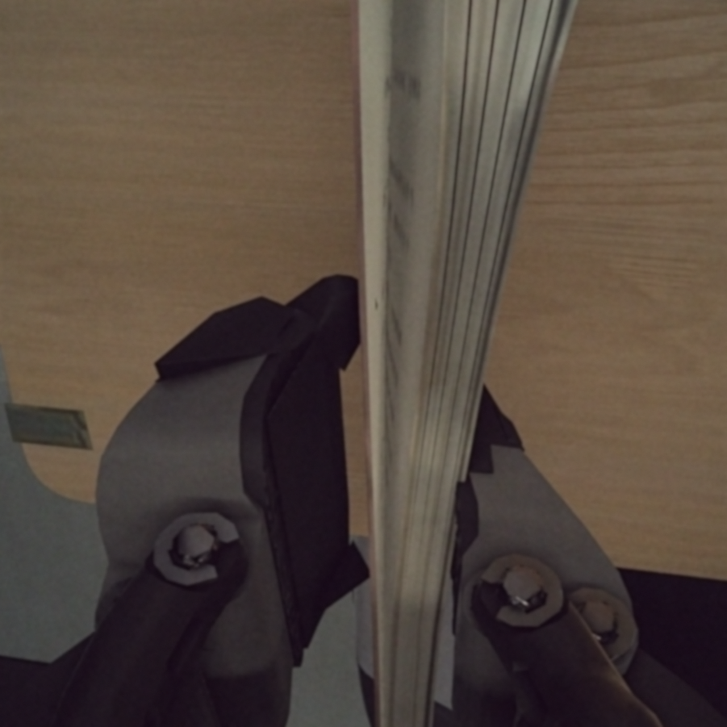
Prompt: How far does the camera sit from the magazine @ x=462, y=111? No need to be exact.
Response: ~11 centimeters.

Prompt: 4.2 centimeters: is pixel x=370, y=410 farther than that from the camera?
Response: Yes.

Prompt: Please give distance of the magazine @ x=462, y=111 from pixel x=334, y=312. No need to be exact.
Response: ~4 centimeters.

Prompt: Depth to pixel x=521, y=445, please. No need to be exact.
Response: ~11 centimeters.

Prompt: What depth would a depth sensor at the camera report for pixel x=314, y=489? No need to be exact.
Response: ~11 centimeters.

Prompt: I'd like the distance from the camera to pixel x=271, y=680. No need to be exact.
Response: ~10 centimeters.

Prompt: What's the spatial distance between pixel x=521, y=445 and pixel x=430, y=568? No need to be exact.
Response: ~2 centimeters.

